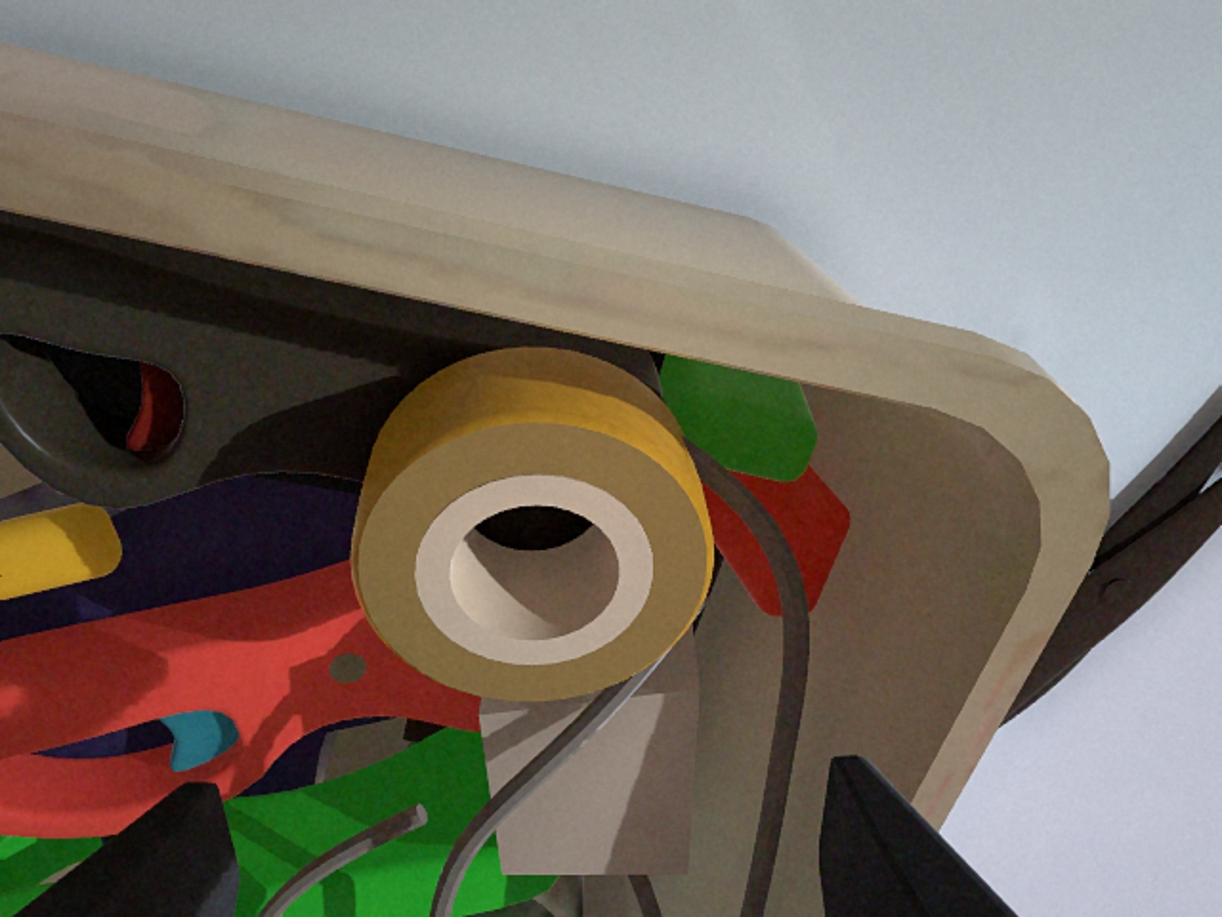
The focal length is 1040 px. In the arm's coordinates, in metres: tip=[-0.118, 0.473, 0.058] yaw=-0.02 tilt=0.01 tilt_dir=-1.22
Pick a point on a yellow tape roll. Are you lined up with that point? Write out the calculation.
Yellow tape roll: pixel (657, 543)
Where the gripper would land: (549, 533)
Offset right in the image ≈ 0.014 m
Offset up in the image ≈ 0.010 m
Image right, in the arm's axes = (cos(yaw), sin(yaw)) = (cos(-0.02), sin(-0.02)) = (1.000, -0.020)
Image up, in the arm's axes = (-sin(yaw), cos(yaw)) = (0.020, 1.000)
Move = offset right × image right + offset up × image up = 0.014 × (1.000, -0.020) + 0.010 × (0.020, 1.000) = (0.014, 0.010) m
Target = tip + move = (-0.118, 0.473) + (0.014, 0.010) = (-0.104, 0.483) m
Distance to move = √(0.014² + 0.010²) = 0.017 m
Lined up (within 0.02 m)? 0.017 < 0.02, so yes
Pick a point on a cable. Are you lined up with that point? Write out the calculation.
Cable: pixel (319, 872)
Where the gripper would land: (549, 533)
Offset right in the image ≈ -0.037 m
Offset up in the image ≈ -0.055 m
Image right, in the arm's axes = (cos(yaw), sin(yaw)) = (cos(-0.02), sin(-0.02)) = (1.000, -0.020)
Image up, in the arm's axes = (-sin(yaw), cos(yaw)) = (0.020, 1.000)
Move = offset right × image right + offset up × image up = -0.037 × (1.000, -0.020) + (-0.055) × (0.020, 1.000) = (-0.038, -0.054) m
Target = tip + move = (-0.118, 0.473) + (-0.038, -0.054) = (-0.156, 0.419) m
Distance to move = √((-0.038)² + (-0.054)²) = 0.066 m
Lined up (within 0.02 m)? 0.066 ≥ 0.02, so no
